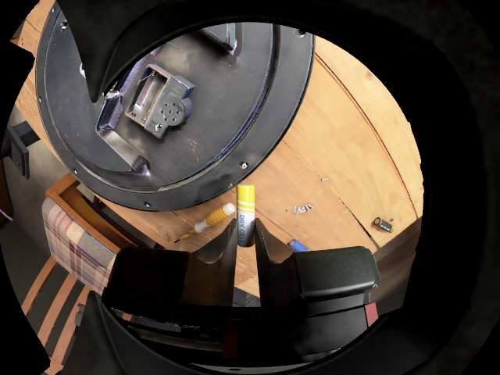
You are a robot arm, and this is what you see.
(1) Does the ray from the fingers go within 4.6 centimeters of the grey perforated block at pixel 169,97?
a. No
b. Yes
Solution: a. No
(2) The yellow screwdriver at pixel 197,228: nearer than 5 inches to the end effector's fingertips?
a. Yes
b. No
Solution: b. No
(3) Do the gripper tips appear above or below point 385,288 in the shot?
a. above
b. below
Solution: a. above
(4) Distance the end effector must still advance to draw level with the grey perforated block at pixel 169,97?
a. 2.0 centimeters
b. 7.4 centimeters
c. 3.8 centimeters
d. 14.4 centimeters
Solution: b. 7.4 centimeters
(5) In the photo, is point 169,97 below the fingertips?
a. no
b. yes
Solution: a. no
